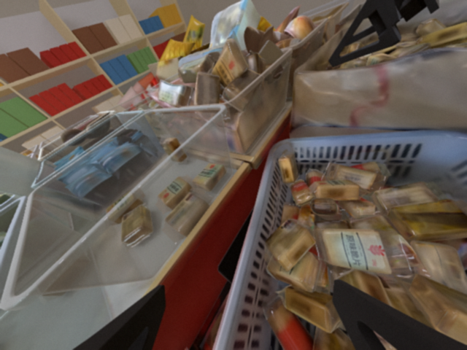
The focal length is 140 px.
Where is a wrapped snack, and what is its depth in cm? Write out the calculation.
Location: (381, 251)
Endpoints: (363, 270), (367, 228)
Apparent size = sqrt((367 - 363)^2 + (270 - 228)^2) = 42 px
Real size ≈ 5.3 cm
Depth = focal length * real size / apparent size = 140 * 5.3 / 42 = 17.7 cm
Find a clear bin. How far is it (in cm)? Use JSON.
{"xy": [253, 117], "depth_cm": 30.5}
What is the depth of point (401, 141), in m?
0.270
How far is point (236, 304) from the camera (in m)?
0.179
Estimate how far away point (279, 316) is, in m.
0.209
